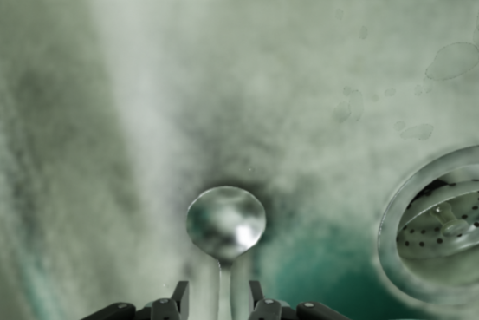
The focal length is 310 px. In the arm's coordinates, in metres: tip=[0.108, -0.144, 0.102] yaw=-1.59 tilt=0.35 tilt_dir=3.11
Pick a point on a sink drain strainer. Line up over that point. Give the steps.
Sink drain strainer: pixel (436, 222)
Where the gripper would land: (219, 286)
Error right in the image ≈ 0.164 m
Error up in the image ≈ 0.028 m
Image right, in the arm's axes = (cos(yaw), sin(yaw)) = (cos(-1.59), sin(-1.59)) = (-0.019, -1.000)
Image up, in the arm's axes = (-sin(yaw), cos(yaw)) = (1.000, -0.019)
Move = error right * image right + error up * image up = 0.164 * (-0.019, -1.000) + 0.028 * (1.000, -0.019) = (0.025, -0.165) m
Target = tip + move = (0.108, -0.144) + (0.025, -0.165) = (0.133, -0.309) m
Length of the move = sqrt(0.025^2 + (-0.165)^2) = 0.167 m
Lined up to begin with (within 0.02 m)? 0.167 >= 0.02, so no
